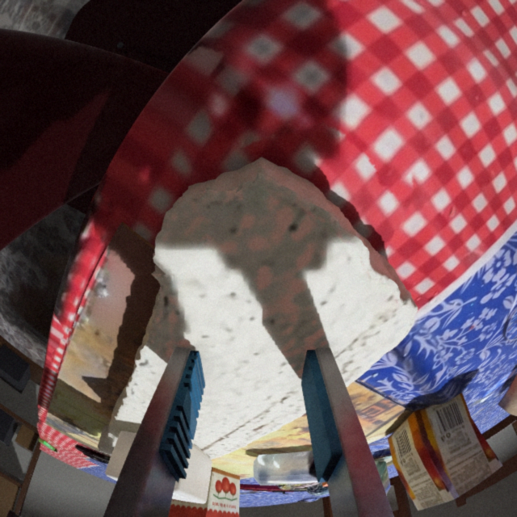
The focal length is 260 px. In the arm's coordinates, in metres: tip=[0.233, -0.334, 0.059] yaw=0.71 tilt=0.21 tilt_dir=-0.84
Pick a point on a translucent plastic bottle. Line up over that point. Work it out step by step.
Translucent plastic bottle: at (284, 470)
Spot straight below the gripper: (253, 322)
Gap right in the picture ≈ 0.030 m
Gap up in the picture ≈ -0.205 m
Picture right, in the arm's axes = (cos(yaw), sin(yaw)) = (cos(0.71), sin(0.71)) = (0.758, 0.652)
Picture up, in the arm's axes = (-sin(yaw), cos(yaw)) = (-0.652, 0.758)
Move = gap right × picture right + gap up × picture up = 0.030 × (0.758, 0.652) + (-0.205) × (-0.652, 0.758) = (0.156, -0.136) m
Goal = tip + move = (0.233, -0.334) + (0.156, -0.136) = (0.389, -0.470) m
Distance to move = √(0.156² + (-0.136)²) = 0.207 m
Lined up already (within 0.02 m)? 0.207 ≥ 0.02, so no
